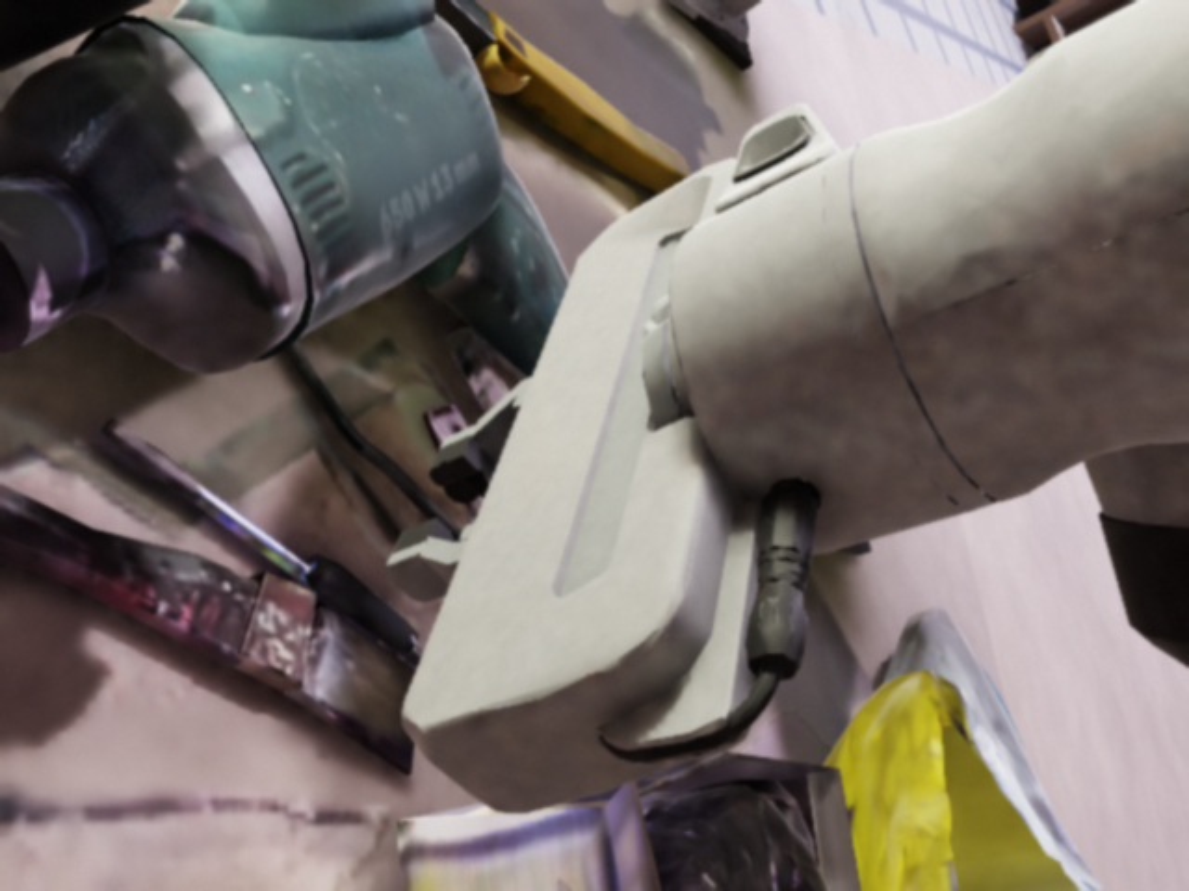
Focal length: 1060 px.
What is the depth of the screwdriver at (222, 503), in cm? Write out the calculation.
True span ≈ 13.8 cm
Opposite edges: (109, 421), (415, 642)
Apparent span = sqrt((415 - 109)^2 + (642 - 421)^2) = 377 px
Depth = focal length * true span / apparent span = 1060 * 13.8 / 377 = 38.8 cm
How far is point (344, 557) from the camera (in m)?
0.410
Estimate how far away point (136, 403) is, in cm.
35.8
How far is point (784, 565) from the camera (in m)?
0.211
